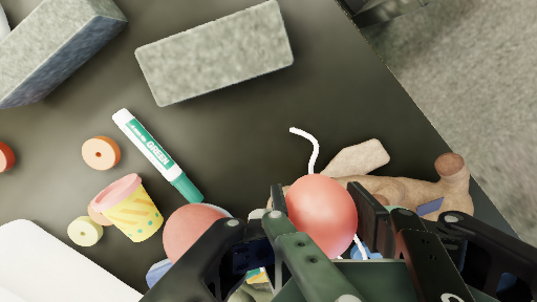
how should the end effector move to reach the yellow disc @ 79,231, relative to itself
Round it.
Left 9in / down 4in / forward 5in.

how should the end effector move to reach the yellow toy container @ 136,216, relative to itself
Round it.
Left 6in / down 2in / forward 4in.

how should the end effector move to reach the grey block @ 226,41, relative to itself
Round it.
Left 2in / up 4in / forward 4in.

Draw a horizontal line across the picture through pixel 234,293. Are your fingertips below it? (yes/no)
No.

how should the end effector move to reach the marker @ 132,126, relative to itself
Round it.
Left 6in / up 1in / forward 5in.

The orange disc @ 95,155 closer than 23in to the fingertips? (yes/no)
Yes.

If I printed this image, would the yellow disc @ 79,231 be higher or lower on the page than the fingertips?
Lower.

